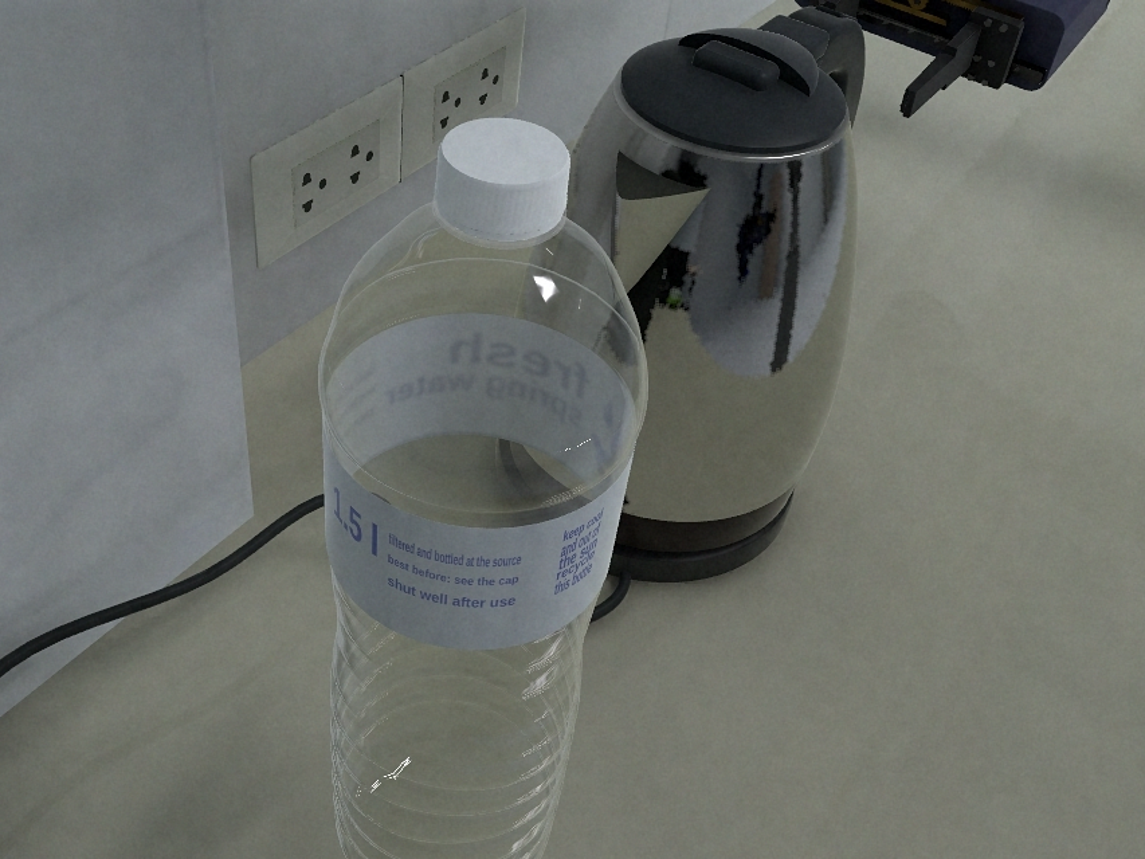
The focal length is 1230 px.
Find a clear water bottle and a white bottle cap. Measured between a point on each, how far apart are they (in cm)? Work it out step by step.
Clear water bottle: pixel (475, 485), depth ≈ 29.8 cm
White bottle cap: pixel (506, 167), depth ≈ 27.9 cm
Gap in the image plane ≈ 7.3 cm
Depth gap = 29.8 - 27.9 = 1.9 cm
Distance = √(gap in the image plane² + depth gap²) = √(7.3² + 1.9²) = 7.5 cm
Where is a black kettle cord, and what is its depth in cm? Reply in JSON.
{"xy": [40, 642], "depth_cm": 49.2}
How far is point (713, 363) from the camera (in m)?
0.513
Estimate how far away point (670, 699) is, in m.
0.556
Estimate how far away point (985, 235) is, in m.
0.851
